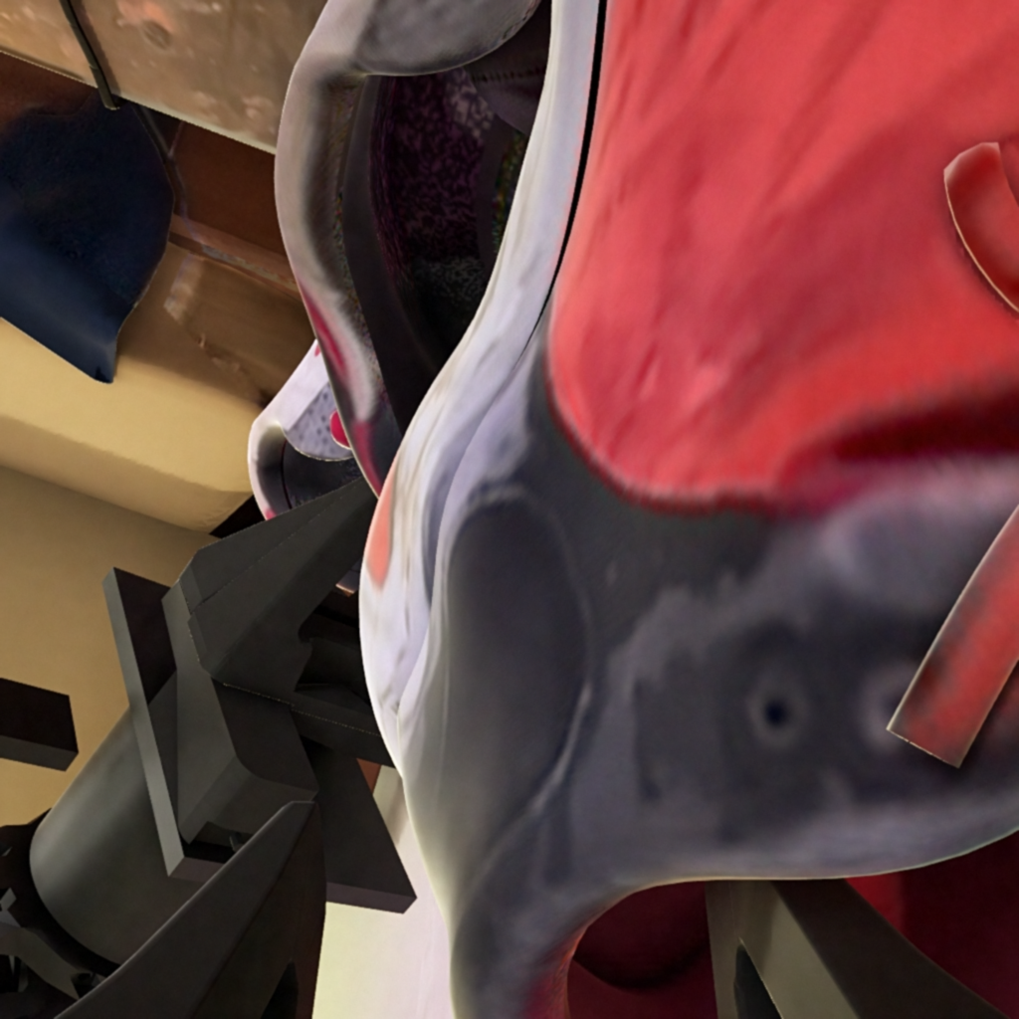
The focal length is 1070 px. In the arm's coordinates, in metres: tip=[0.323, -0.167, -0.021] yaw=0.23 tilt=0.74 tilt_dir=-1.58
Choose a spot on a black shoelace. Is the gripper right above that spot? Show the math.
Black shoelace: pixel (76, 24)
Where the gripper would land: (590, 503)
Gap right in the image ≈ -0.190 m
Gap up in the image ≈ -0.138 m (measured parallel to the ground, though from here the point appears above the landing spot)
Image right, in the arm's axes = (cos(yaw), sin(yaw)) = (cos(0.23), sin(0.23)) = (0.974, 0.228)
Image up, in the arm's axes = (-sin(yaw), cos(yaw)) = (-0.228, 0.974)
Move = gap right * image right + gap up * image up = -0.190 * (0.974, 0.228) + (-0.138) * (-0.228, 0.974) = (-0.154, -0.178) m
Goal = tip + move = (0.323, -0.167) + (-0.154, -0.178) = (0.169, -0.345) m
Distance to move = sqrt((-0.154)^2 + (-0.178)^2) = 0.235 m
Lined up (within 0.02 m)? 0.235 >= 0.02, so no
